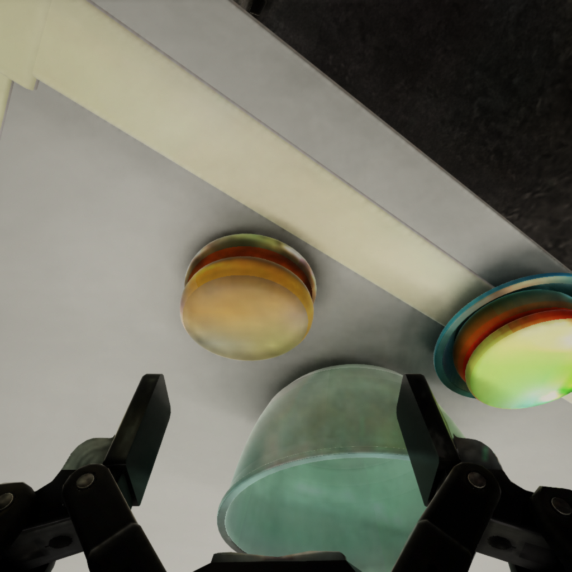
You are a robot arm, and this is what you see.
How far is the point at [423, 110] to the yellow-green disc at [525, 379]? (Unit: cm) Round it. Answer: ~85cm
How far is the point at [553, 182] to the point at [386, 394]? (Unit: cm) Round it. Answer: ~107cm
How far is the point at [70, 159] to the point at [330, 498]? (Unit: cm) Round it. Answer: ~28cm
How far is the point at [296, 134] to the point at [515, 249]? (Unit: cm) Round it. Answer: ~13cm
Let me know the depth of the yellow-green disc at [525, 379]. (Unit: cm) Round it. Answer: It's roughly 21cm from the lens.
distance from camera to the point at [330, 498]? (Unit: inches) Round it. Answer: Its depth is about 12in.
